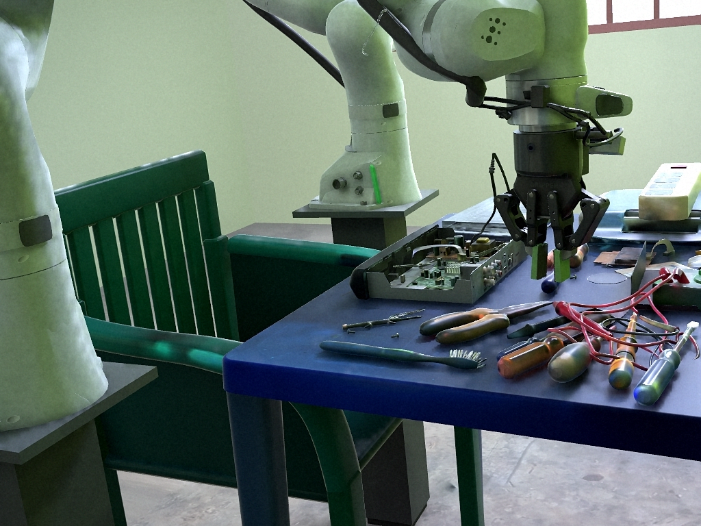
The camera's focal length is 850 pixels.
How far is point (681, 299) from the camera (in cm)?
96.8
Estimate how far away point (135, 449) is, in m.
1.34
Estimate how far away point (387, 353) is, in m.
0.92
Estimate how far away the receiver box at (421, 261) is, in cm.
120.4
